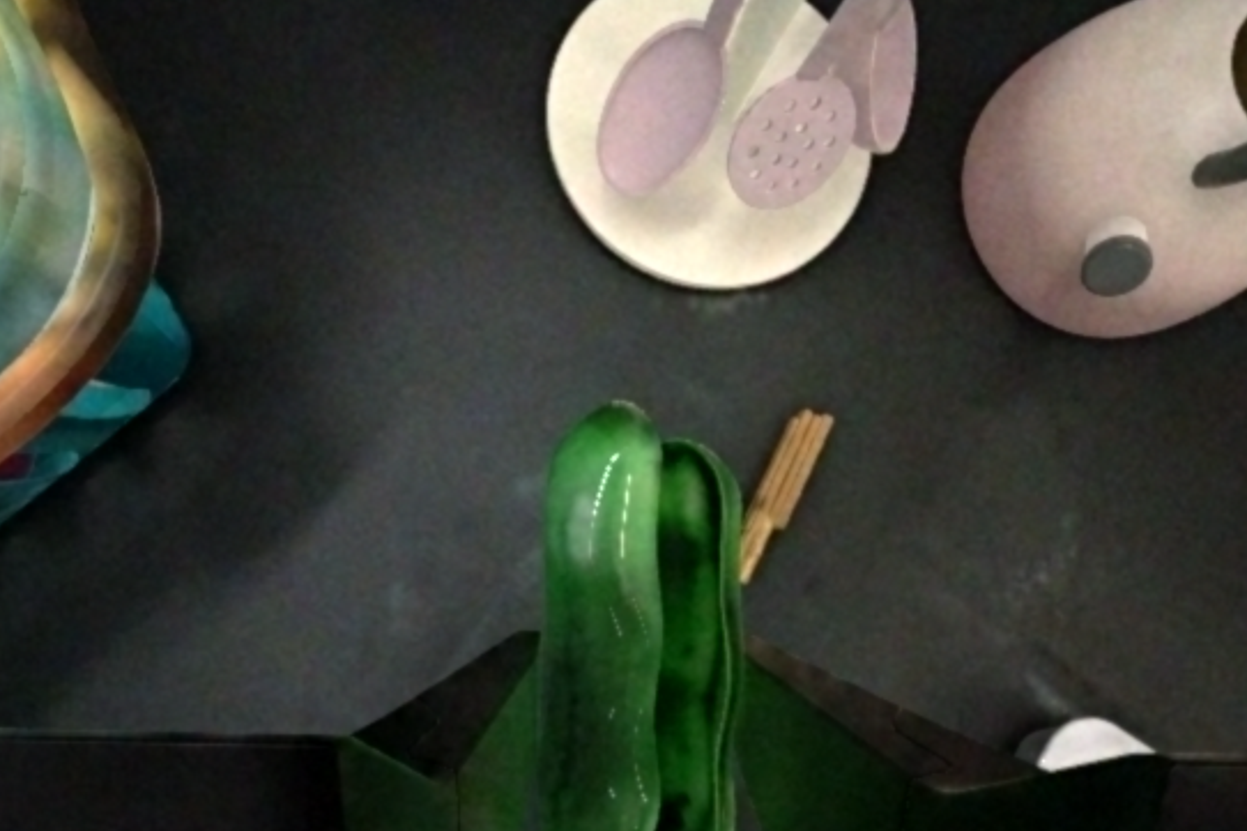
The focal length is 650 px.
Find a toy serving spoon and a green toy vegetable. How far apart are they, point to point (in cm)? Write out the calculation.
Toy serving spoon: at (652, 136), depth ~ 20.8 cm
Green toy vegetable: at (615, 606), depth ~ 9.4 cm
Gap across the image ~ 13.5 cm
Depth gap = 20.8 - 9.4 = 11.4 cm
Straight-line distance = sqrt(gap across the image**2 + depth gap**2) = sqrt(13.5**2 + 11.4**2) = 17.7 cm
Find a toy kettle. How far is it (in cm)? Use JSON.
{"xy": [1068, 173], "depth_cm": 22.4}
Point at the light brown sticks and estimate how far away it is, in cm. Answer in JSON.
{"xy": [790, 456], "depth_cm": 24.6}
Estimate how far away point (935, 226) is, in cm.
26.5
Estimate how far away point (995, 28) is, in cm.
27.3
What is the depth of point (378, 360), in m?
0.238
